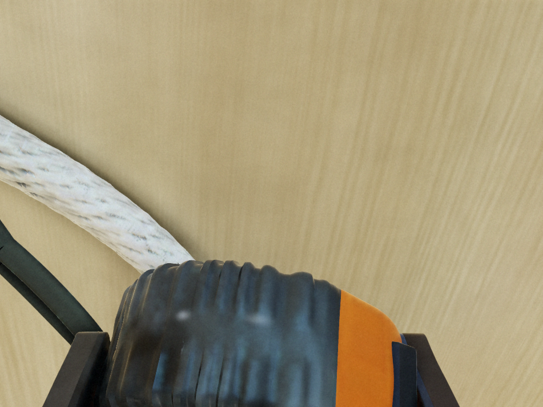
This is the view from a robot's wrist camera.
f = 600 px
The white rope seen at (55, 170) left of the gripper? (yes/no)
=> yes
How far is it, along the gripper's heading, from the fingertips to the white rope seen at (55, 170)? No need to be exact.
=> For the fingertips to be even with the white rope seen at (55, 170), the arm must advance 0.05 m.
